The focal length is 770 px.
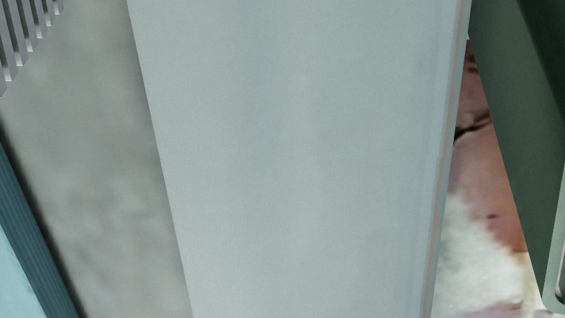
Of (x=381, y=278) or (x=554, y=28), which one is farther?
(x=554, y=28)

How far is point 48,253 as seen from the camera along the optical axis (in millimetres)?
212

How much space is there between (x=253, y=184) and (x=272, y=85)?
0.029 meters

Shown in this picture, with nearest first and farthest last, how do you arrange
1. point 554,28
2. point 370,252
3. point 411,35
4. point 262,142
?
point 411,35
point 262,142
point 370,252
point 554,28

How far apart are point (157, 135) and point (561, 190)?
0.248 meters

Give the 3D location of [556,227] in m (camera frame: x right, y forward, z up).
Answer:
(0.133, 0.376, -0.033)

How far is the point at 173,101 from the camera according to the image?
0.528ft

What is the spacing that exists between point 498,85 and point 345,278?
324 mm

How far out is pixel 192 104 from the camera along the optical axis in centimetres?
16.1

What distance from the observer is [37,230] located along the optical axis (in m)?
0.205

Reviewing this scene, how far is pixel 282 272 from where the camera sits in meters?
0.199

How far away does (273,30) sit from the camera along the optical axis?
0.486 feet

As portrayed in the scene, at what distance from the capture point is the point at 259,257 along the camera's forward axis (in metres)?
0.195

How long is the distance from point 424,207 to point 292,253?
0.035 m

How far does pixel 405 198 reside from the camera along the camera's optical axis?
17.9cm

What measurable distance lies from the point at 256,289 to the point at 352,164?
0.051 m

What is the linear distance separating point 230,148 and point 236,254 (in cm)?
3.6

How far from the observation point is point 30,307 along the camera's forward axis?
0.671 ft

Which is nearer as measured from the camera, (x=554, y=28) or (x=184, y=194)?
(x=184, y=194)

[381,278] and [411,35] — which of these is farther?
[381,278]

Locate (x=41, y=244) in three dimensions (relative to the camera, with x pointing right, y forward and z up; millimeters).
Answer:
(-64, 208, -23)

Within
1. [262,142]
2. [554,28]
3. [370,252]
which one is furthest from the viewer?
[554,28]

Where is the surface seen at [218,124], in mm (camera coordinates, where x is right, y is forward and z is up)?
(-14, 165, 7)
